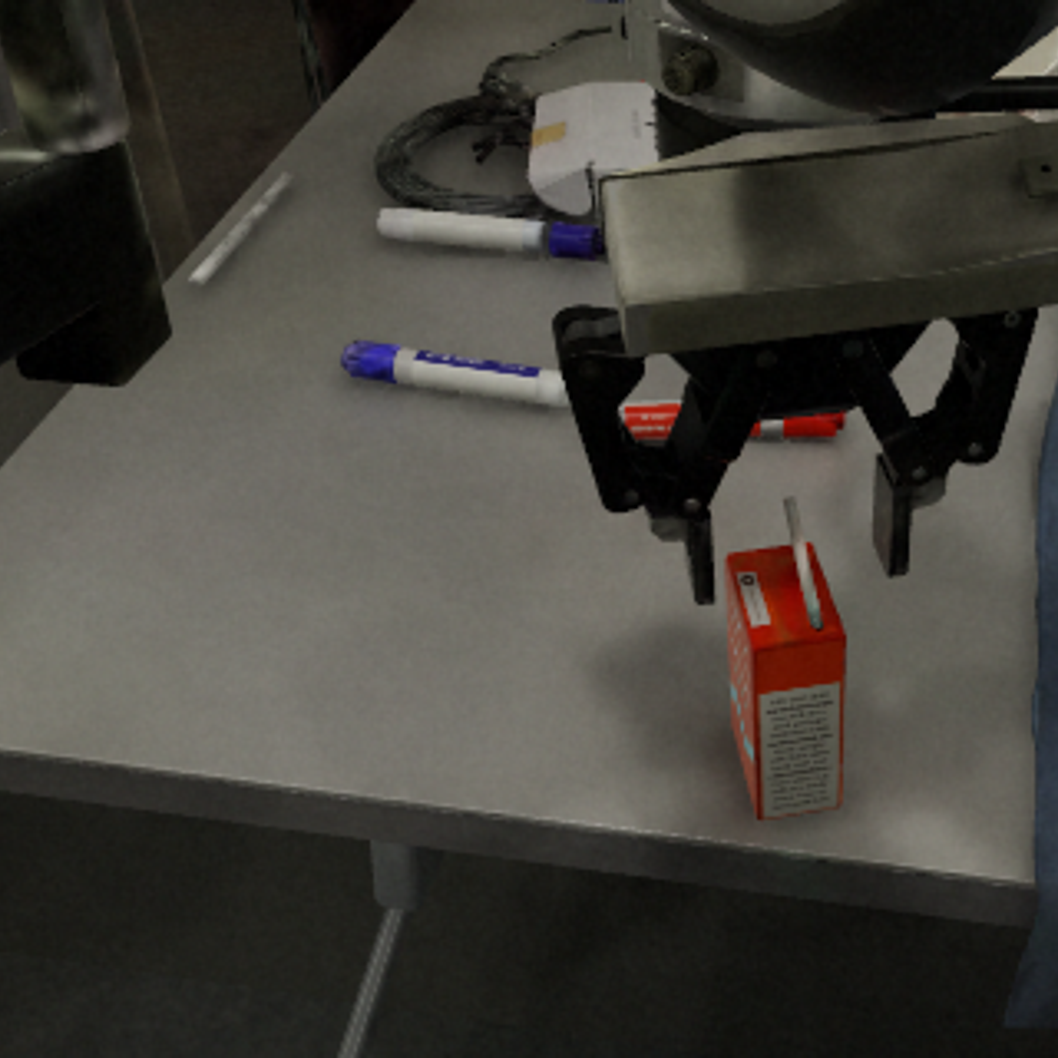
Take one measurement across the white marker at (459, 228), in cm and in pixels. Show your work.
Real span ≈ 9.9 cm
Opposite edges: (377, 221), (548, 237)
Span in the image = √((548 - 377)² + (237 - 221)²) = 172 px
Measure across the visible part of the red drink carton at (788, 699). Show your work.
Real span ≈ 9.8 cm
Opposite edges: (782, 545), (794, 815)
Span in the image = √((794 - 782)² + (815 - 545)²) = 270 px
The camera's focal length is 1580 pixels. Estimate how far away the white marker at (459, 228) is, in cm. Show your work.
Depth = focal length · real span / span in the image = 1580 · 9.9 / 172 = 90.9 cm
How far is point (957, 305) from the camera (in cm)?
35.2
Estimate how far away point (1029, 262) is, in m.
0.344
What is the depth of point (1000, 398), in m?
0.478
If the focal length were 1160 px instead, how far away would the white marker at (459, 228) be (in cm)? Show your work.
Depth = focal length · real span / span in the image = 1160 · 9.9 / 172 = 66.8 cm
